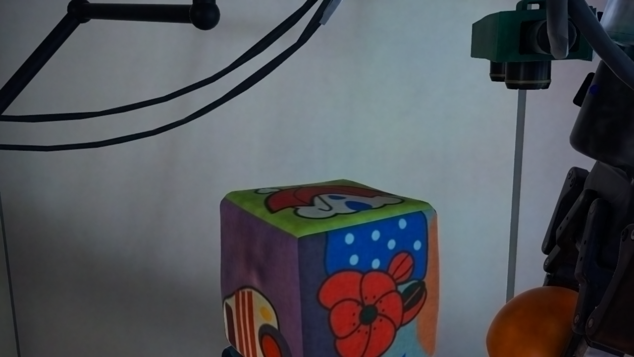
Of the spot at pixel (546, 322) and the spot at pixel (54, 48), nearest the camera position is the spot at pixel (546, 322).
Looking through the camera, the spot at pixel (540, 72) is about 27.1 cm away.
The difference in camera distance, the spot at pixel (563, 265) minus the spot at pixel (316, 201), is 9.7 cm.
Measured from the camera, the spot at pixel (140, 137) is 43.3 cm away.
